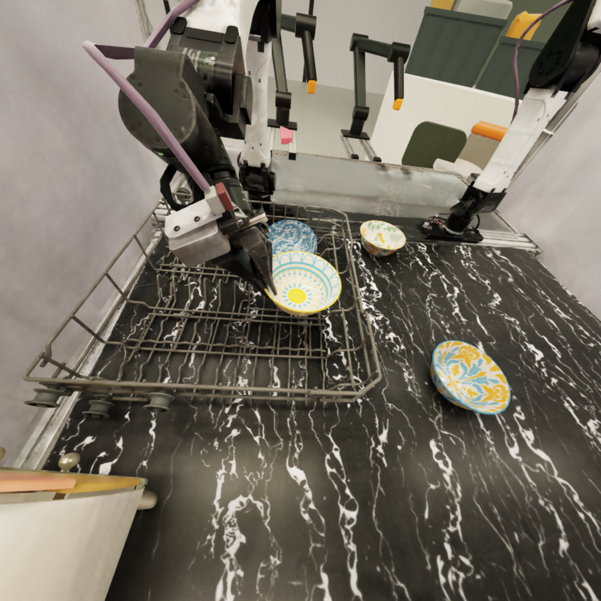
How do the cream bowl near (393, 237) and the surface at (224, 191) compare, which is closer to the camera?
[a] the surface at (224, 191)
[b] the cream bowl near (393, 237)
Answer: a
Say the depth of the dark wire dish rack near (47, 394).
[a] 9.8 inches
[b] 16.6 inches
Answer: a
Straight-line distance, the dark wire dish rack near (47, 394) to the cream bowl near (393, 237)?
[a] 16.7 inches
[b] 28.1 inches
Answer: b
